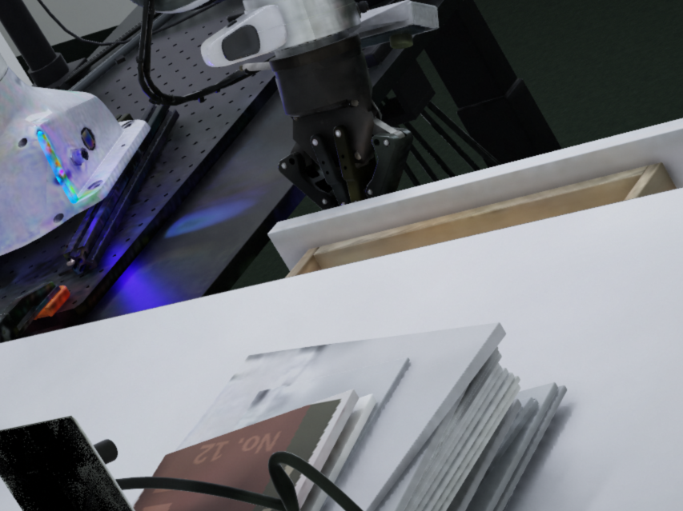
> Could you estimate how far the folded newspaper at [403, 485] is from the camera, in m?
1.79m.
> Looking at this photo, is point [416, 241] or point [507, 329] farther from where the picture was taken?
Point [416, 241].
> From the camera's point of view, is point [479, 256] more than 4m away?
No.
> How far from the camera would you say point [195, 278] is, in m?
2.85m.
